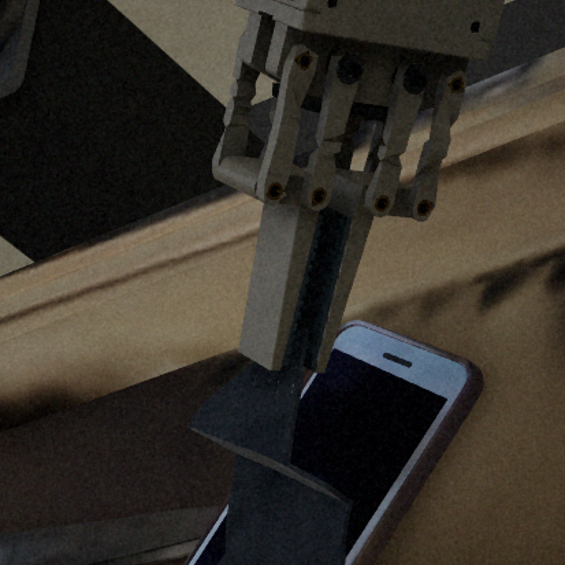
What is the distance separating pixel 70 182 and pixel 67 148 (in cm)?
3.6

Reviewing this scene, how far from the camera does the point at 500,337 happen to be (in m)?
0.968

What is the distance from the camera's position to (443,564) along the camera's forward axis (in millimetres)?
922

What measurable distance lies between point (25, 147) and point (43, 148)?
11mm

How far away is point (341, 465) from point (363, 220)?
199 millimetres

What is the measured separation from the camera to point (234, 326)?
1057 millimetres

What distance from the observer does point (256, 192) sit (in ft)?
2.478

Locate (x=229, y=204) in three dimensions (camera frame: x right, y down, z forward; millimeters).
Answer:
(-23, -34, 1020)

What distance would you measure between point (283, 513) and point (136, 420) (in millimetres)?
257

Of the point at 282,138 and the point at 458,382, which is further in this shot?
the point at 458,382

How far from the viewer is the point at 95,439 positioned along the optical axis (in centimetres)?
109.6

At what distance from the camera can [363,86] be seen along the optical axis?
2.520ft

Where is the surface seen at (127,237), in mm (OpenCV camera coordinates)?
(-70, -21, 1053)

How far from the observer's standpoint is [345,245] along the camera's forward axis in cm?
78.7

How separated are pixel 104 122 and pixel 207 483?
1.587 ft

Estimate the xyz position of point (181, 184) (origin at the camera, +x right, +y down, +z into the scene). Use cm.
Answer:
(-6.6, -6.5, 152.0)

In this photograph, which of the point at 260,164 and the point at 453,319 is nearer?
the point at 260,164

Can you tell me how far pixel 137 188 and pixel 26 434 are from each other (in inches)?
14.90

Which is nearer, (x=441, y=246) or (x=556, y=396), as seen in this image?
(x=556, y=396)

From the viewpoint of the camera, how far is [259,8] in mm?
754

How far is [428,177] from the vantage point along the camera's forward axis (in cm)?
79.1

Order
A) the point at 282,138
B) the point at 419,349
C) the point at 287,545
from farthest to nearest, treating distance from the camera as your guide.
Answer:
the point at 419,349
the point at 287,545
the point at 282,138

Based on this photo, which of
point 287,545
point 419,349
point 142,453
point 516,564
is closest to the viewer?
point 287,545
